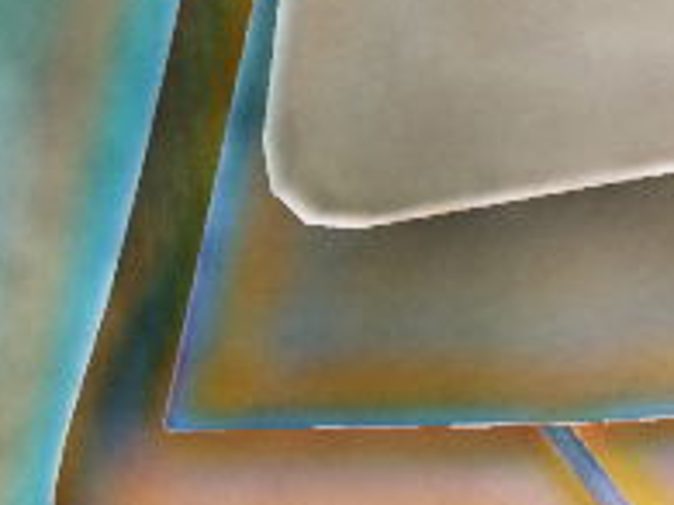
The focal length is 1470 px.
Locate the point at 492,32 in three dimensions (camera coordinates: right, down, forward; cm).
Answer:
(1.1, -1.5, 10.1)

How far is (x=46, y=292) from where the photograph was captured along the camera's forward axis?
11.1 cm

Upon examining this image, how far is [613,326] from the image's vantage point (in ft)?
0.420

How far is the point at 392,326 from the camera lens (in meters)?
0.129

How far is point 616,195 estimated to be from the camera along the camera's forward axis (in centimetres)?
12.6

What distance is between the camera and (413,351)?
5.10 inches

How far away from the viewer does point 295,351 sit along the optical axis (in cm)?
13.0

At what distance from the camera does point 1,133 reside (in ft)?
0.345

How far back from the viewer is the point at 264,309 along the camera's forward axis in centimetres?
12.9

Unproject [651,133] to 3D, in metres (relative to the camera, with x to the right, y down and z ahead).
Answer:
(0.022, -0.008, 0.102)

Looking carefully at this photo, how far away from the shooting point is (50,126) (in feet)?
0.348
